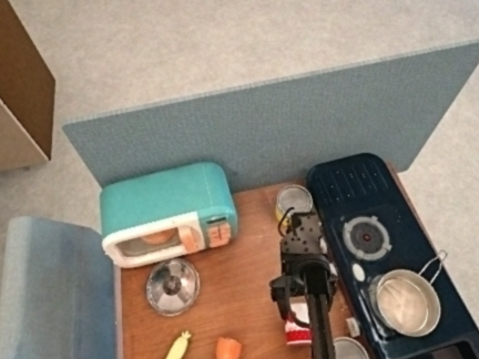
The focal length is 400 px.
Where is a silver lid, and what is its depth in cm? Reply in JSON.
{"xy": [167, 289], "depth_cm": 71.3}
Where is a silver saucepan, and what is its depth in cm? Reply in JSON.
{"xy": [414, 297], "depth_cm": 65.3}
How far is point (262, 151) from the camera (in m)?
0.736
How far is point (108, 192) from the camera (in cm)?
66.6
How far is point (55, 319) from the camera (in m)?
0.703
